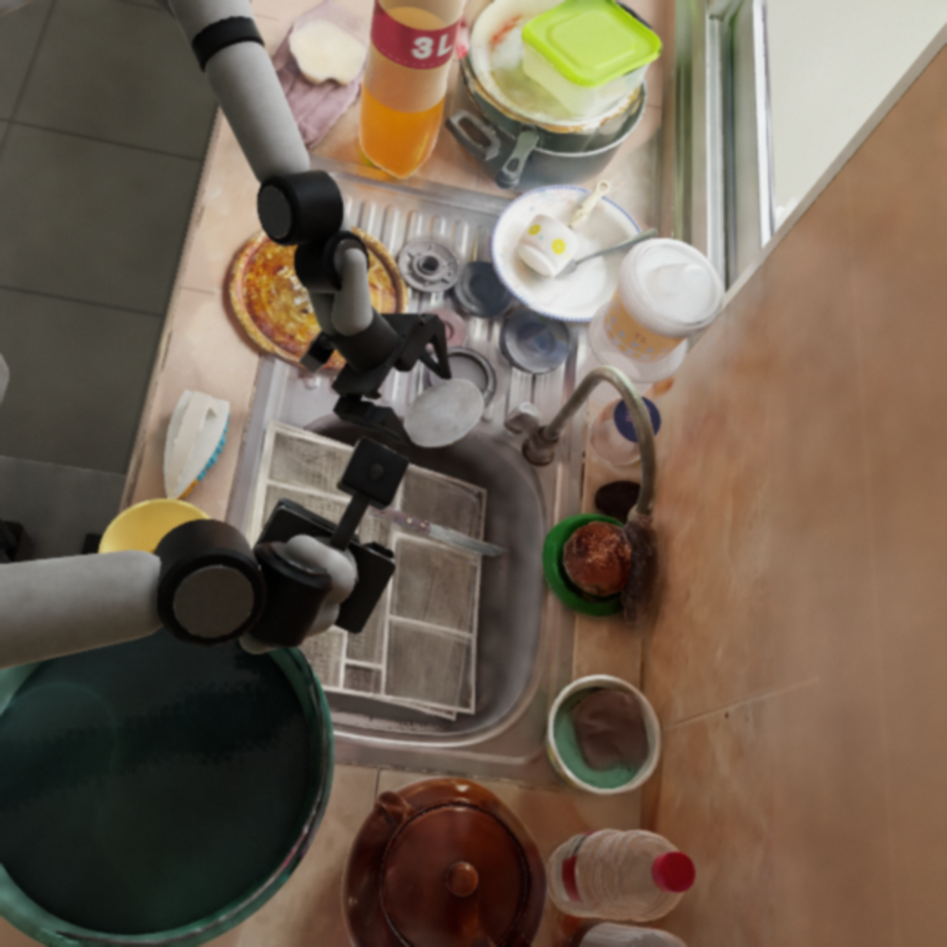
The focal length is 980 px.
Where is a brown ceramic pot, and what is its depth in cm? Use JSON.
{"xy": [373, 835], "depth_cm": 97.8}
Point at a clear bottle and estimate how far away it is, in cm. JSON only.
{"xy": [625, 861], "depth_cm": 86.8}
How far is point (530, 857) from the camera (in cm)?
99.0
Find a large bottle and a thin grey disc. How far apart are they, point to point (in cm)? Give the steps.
Large bottle: at (418, 98), depth ≈ 124.0 cm
Thin grey disc: at (449, 407), depth ≈ 104.5 cm
Difference across the image ≈ 40.9 cm
Depth difference = 124.0 − 104.5 = 19.5 cm
Total distance = √(difference across the image² + depth difference²) = √(40.9² + 19.5²) = 45.3 cm
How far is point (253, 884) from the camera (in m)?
0.811
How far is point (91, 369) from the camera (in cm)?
214.3
